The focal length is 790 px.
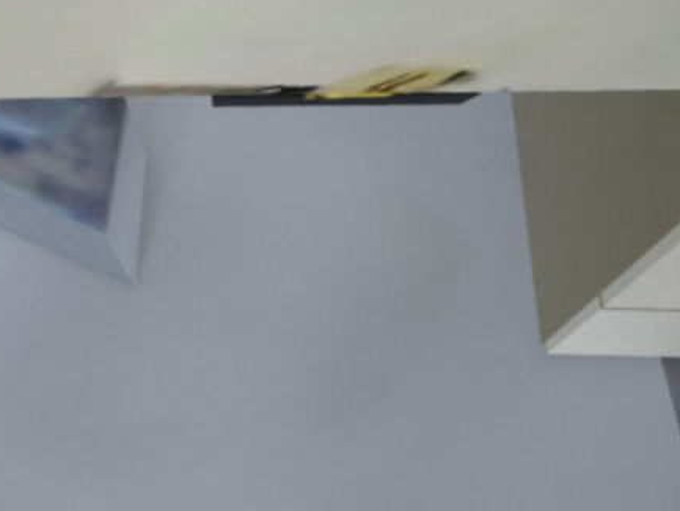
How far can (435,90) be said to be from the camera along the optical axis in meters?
0.386

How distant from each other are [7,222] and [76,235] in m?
0.145

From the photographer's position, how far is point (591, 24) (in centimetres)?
34.2

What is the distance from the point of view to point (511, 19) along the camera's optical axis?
0.336 m

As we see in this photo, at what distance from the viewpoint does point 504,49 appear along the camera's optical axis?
356mm

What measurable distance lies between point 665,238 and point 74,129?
0.592m

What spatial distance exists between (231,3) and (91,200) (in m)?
0.539

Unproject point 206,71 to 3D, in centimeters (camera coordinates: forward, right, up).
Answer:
(36.1, -6.2, 8.6)

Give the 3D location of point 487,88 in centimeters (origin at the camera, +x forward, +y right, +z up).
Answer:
(38.6, 7.2, 8.1)

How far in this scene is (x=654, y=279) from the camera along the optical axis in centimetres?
69.6

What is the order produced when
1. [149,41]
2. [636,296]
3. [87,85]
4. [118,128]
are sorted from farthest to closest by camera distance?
[118,128] → [636,296] → [87,85] → [149,41]

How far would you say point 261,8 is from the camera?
12.60 inches

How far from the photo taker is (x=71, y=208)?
31.64 inches

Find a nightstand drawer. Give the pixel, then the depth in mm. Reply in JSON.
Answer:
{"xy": [650, 337], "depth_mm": 869}

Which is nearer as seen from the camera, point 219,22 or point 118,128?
point 219,22

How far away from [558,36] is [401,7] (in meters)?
0.075

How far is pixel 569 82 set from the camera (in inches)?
15.14

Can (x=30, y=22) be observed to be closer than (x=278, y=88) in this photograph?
Yes
